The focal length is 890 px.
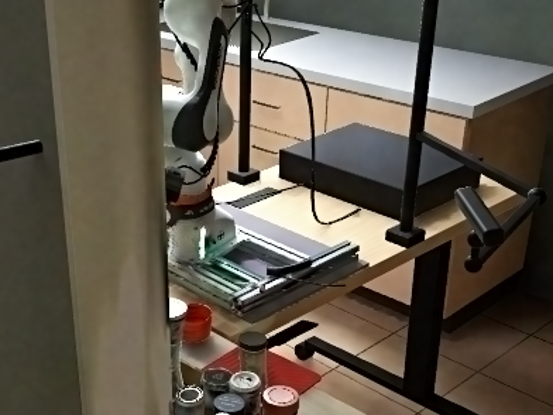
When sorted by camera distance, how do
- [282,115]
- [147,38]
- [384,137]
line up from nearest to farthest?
[147,38] → [384,137] → [282,115]

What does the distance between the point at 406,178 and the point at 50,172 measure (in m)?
1.504

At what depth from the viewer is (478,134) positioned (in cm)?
315.6

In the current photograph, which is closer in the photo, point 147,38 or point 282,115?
point 147,38

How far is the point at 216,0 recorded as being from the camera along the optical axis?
5.643 ft

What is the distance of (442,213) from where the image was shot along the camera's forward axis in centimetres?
243.0

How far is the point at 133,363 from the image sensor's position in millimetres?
899

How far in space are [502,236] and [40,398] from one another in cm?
80.2

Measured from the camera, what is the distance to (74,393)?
0.876 m

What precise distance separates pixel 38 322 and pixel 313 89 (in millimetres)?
2670

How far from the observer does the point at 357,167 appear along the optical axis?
247.8 cm

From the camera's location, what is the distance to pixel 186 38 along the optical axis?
5.622 feet

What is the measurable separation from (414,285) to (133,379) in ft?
6.571

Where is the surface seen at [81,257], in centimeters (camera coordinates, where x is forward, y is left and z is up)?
(80.3, 18.0, -4.6)

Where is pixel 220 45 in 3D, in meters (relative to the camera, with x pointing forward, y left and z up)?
(1.677, 0.106, 0.300)

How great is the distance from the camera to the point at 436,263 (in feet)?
9.001

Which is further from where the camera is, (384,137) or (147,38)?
(384,137)

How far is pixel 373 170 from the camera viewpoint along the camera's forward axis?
2.461 meters

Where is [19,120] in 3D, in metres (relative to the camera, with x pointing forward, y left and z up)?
(0.792, 0.234, 0.080)

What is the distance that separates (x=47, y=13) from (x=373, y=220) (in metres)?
1.732

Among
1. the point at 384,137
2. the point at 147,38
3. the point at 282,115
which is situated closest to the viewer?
the point at 147,38

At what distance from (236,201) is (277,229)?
0.217 m

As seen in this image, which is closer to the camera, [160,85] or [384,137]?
[160,85]
